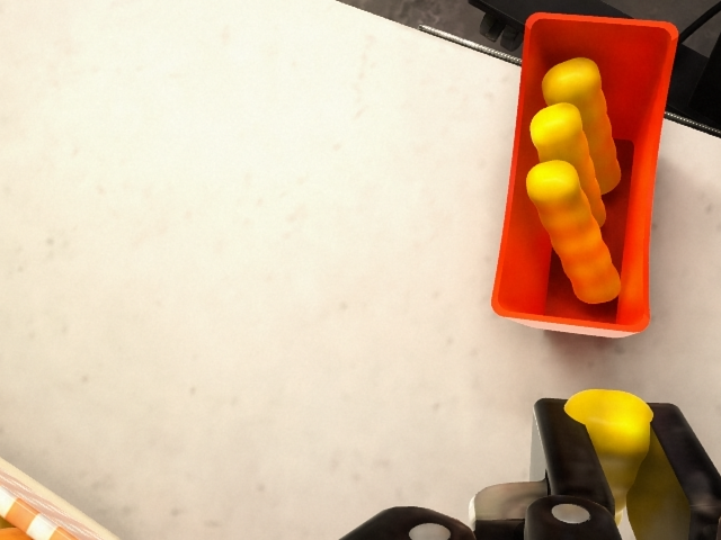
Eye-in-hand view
In this picture, how far from the camera is the spot at pixel (215, 323)? Roughly is fine. Use a full sentence.
The distance from the camera to the spot at pixel (215, 323) comes out to 0.30 m.

Judging from the image, how far is the spot at pixel (53, 347) from the yellow toy fry near (548, 187)? Roughly is fine. Reply in plain English.
Straight-line distance, the spot at pixel (53, 347) to the yellow toy fry near (548, 187): 0.17 m.

How much distance lies between the spot at pixel (334, 537) and the spot at pixel (643, 69), point to point? Roughly is fine. Use a full sentence.
Measured point to point, the spot at pixel (334, 537) and the spot at pixel (643, 69) are 0.16 m apart.

Depth to the spot at pixel (596, 489), please. Roughly is fine. Use a full sentence.
Relative to the camera, the spot at pixel (596, 489) sits at a depth of 0.13 m.

I need to know: is the yellow toy fry near (548, 187) over 0.15 m from the camera?
yes

